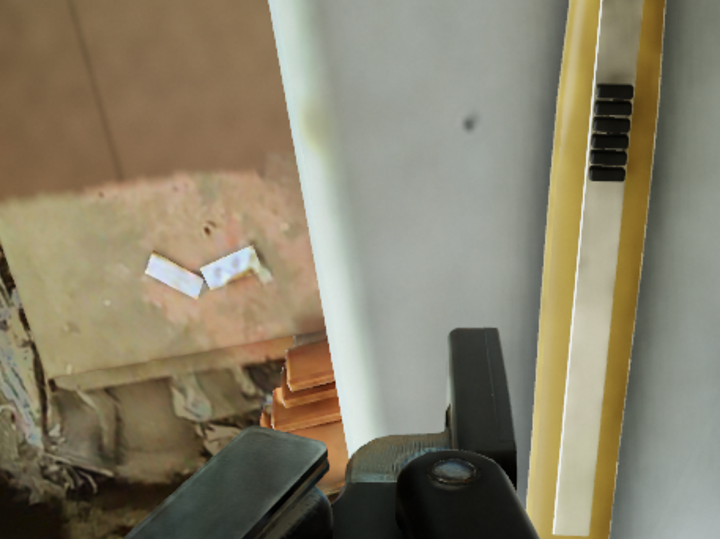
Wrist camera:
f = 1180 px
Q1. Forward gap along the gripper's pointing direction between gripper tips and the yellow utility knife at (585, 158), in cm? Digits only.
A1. 2.6

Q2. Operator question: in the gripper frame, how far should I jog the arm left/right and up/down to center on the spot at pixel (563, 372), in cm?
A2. 0.3 to the left and 1.0 down

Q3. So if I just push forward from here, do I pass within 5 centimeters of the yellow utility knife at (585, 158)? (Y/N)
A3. Y.

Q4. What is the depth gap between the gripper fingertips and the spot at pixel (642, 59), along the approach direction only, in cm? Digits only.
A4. 2.6

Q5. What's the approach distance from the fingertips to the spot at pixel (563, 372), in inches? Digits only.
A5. 1.0

